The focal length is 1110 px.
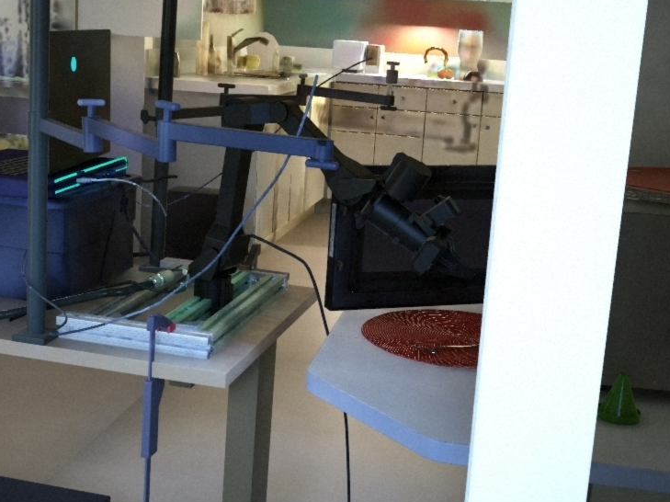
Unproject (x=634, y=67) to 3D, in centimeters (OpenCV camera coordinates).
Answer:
(21.8, -13.3, 81.5)

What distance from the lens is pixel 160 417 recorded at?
3.56 m

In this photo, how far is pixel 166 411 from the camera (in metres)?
3.63

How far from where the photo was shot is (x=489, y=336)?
2.879 feet

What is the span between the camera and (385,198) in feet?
6.10

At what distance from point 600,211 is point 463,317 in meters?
1.37

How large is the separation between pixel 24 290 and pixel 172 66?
22.08 inches

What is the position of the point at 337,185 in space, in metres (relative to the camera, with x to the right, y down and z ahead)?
(0.005, -0.111, 1.872)

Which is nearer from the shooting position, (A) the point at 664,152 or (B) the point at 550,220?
(B) the point at 550,220

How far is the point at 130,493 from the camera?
117.79 inches

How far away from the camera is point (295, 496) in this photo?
3.05 m

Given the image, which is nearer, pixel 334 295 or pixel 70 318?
pixel 70 318

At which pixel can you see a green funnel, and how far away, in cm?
[621, 391], 168.4 cm

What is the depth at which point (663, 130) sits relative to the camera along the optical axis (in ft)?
7.52

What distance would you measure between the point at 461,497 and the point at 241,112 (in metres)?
1.60

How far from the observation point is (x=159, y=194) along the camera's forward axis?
7.664ft

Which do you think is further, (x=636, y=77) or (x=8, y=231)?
(x=8, y=231)

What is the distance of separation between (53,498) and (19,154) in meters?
0.74
